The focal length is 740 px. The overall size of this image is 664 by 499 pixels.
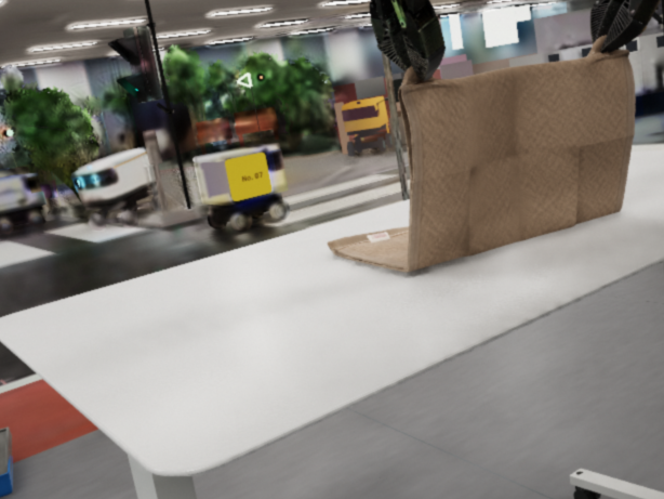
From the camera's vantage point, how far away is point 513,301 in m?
0.69

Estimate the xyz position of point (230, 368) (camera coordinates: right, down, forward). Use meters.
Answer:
(-0.087, 0.102, 0.635)

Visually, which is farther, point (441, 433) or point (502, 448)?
point (441, 433)

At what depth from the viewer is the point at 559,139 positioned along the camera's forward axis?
34.90 inches

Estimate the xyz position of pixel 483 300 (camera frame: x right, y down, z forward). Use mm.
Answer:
(145, 49, 707)

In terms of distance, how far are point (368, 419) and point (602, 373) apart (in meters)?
0.76

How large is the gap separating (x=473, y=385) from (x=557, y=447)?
0.49 metres

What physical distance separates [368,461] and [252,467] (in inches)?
13.55

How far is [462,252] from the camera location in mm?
858

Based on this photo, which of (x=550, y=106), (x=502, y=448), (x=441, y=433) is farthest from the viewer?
(x=441, y=433)

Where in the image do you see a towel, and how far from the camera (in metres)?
[467, 193], 0.831 metres

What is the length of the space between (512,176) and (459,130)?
11.4cm

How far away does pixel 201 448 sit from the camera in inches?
19.50

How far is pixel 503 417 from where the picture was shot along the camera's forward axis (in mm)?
2174

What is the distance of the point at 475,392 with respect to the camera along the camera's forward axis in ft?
7.79

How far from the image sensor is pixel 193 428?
20.84 inches

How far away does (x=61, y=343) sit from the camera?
2.594ft
